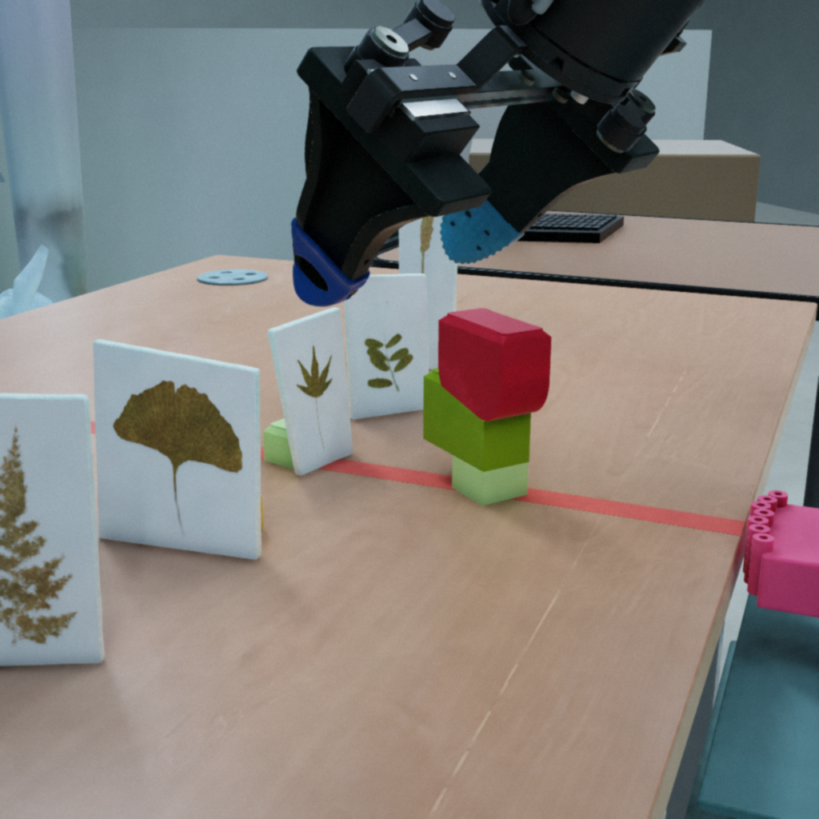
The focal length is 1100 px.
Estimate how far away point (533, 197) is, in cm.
43.1
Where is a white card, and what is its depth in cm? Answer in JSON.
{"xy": [149, 449], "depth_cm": 55.2}
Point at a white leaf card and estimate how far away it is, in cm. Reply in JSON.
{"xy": [291, 441], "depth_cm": 65.3}
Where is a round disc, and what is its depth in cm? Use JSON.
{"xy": [257, 277], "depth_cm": 122.6}
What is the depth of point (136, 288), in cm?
118.5
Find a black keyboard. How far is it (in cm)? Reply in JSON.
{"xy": [554, 233], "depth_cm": 149.8}
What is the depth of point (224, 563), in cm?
54.9
